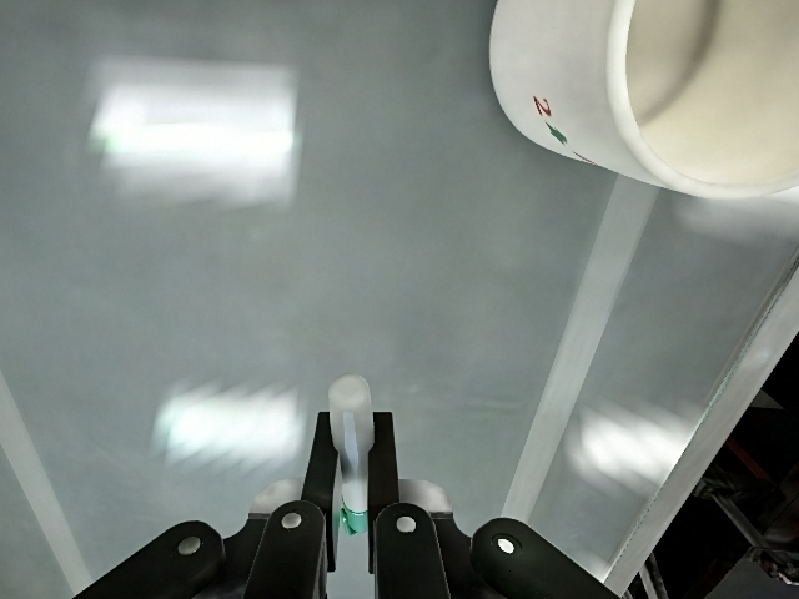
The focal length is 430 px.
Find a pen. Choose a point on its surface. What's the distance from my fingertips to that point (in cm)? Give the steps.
Where the fingertips would meet: at (355, 441), depth ≈ 13.3 cm
Pen: at (346, 397), depth ≈ 8.9 cm
Forward = object depth − fingertip depth = 8.9 − 13.3 = -4.4 cm
Right of the fingertips ≈ -0.1 cm
Down from the fingertips ≈ -2.3 cm
Distance = √(forward² + right² + down²) = √((-4.4)² + (-0.1)² + (-2.3)²) = 5.0 cm
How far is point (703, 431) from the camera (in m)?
0.31
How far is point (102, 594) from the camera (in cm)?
7.2
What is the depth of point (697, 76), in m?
0.19
